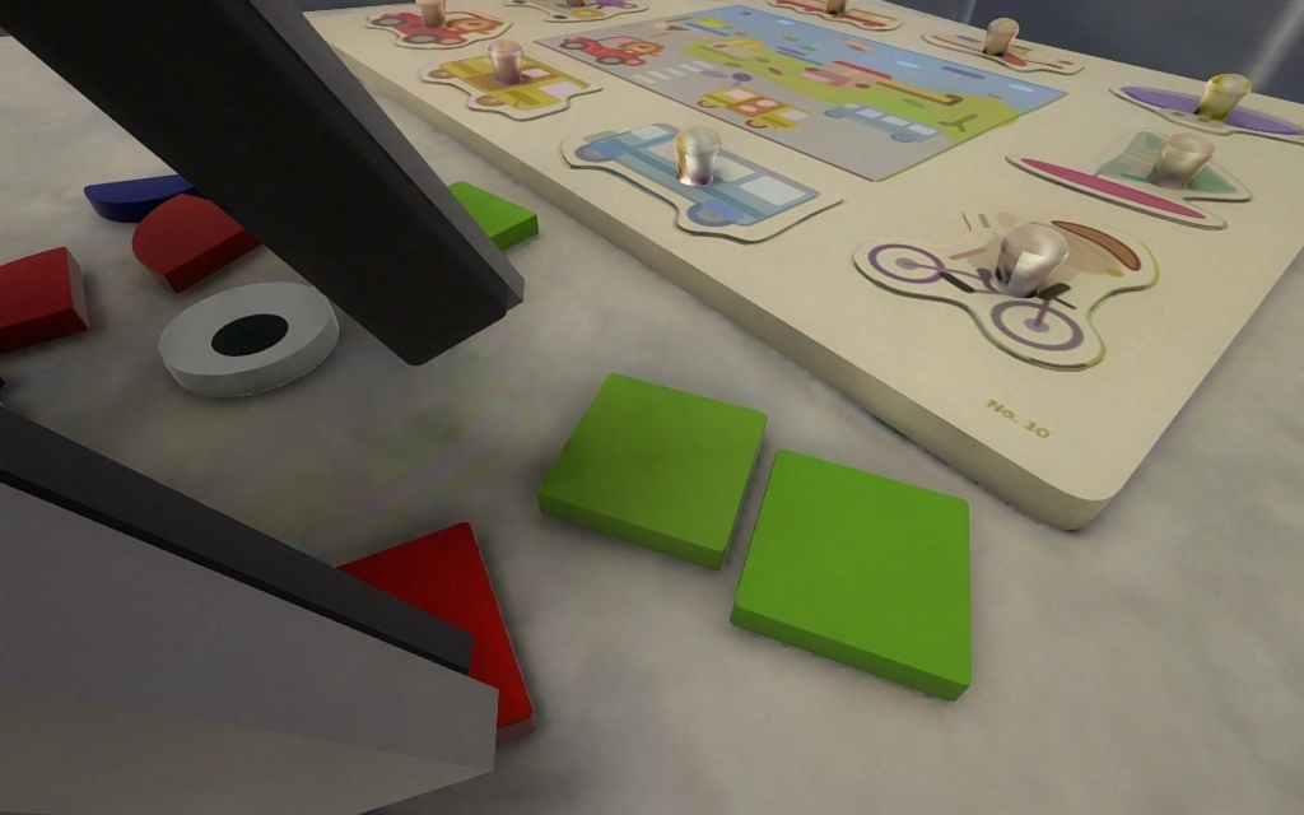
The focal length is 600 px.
Can the hand, opened 5.8 cm, get around the green square at pixel (897,585)? Reply YES or NO.
YES

Compute the depth of the green square at pixel (897,585) in camera coordinates. Give it in cm.
6.9 cm

What's the camera's distance to the wooden vehicle puzzle board at pixel (956,119) (cm)?
17.3 cm

